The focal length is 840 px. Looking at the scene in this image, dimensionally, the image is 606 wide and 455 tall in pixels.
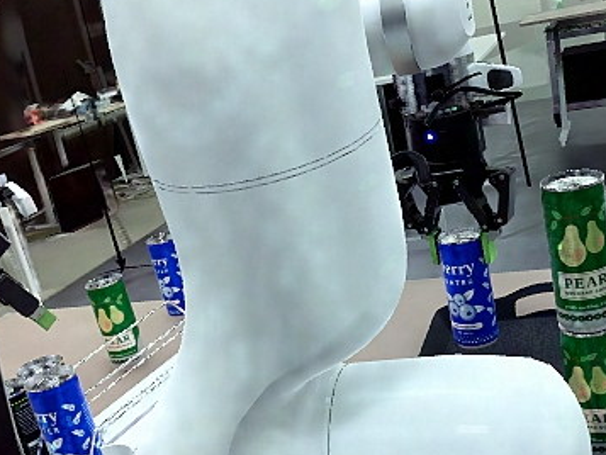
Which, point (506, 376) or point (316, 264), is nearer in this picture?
point (316, 264)

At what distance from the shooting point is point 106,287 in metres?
1.182

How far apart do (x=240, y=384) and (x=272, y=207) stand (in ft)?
0.312

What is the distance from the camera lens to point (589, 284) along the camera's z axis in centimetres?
69.0

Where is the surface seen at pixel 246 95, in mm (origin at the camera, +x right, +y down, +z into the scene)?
(-21, -51, 333)

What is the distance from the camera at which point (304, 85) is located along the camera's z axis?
338 mm

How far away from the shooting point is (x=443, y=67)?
0.845 m

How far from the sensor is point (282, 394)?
15.90 inches

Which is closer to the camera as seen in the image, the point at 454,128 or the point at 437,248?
the point at 454,128

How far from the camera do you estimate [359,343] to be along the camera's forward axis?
394 mm

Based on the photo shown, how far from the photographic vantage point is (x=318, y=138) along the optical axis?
1.134 ft

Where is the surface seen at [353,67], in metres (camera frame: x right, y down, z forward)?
(0.021, -0.066, 0.355)

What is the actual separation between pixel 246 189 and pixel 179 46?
0.061 m

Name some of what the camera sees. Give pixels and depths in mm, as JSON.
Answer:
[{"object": "blue water can", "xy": [479, 301], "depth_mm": 930}, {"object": "green soda can", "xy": [589, 267], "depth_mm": 686}]

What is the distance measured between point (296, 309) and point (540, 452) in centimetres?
14.0

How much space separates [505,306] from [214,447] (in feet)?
2.408

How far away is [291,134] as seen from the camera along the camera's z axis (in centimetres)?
34.1

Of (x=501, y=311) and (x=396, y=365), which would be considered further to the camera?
(x=501, y=311)
